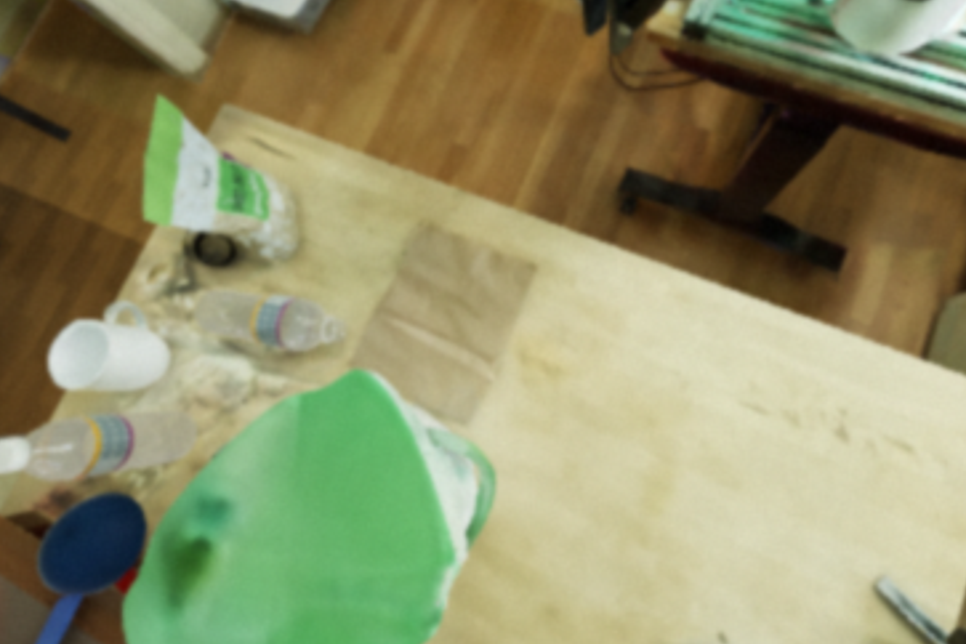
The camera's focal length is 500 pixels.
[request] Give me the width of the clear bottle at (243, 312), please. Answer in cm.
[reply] A grasp on the clear bottle at (243, 312) requires a jaw opening of about 6.0 centimetres.
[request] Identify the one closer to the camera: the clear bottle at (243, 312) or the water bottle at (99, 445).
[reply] Comparing how far the clear bottle at (243, 312) and the water bottle at (99, 445) are from the camera, the nearer is the water bottle.
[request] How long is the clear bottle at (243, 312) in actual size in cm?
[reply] The overall length of the clear bottle at (243, 312) works out to 18.2 centimetres.
